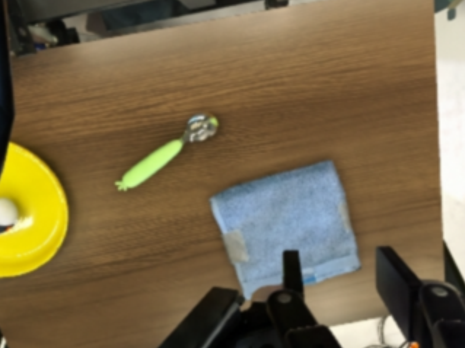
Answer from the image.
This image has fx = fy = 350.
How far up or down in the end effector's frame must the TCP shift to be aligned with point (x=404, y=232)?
The gripper's vertical error to point (x=404, y=232), expressed in its own frame, is 10.6 cm down.
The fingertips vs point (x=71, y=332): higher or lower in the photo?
In the photo, the fingertips appear higher than point (x=71, y=332).
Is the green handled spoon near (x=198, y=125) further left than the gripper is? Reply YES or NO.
YES
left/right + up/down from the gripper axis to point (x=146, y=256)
The gripper should go 19.5 cm left and 13.5 cm down.
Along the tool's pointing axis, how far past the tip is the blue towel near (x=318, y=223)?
That'd be 29.2 cm.
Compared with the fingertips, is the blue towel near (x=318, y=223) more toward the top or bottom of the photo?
The blue towel near (x=318, y=223) is closer to the top edge than the fingertips.
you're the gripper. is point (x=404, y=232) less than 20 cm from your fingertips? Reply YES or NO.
NO
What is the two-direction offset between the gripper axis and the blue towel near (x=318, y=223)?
It's 3.4 cm right and 8.7 cm down.
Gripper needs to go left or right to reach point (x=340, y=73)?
Right, that's it.
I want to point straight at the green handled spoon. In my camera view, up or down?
Should be up.
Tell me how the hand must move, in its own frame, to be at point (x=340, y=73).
The fingertips will meet point (x=340, y=73) after a gripper-frame move of 5.4 cm right, 10.6 cm up and 28.1 cm forward.
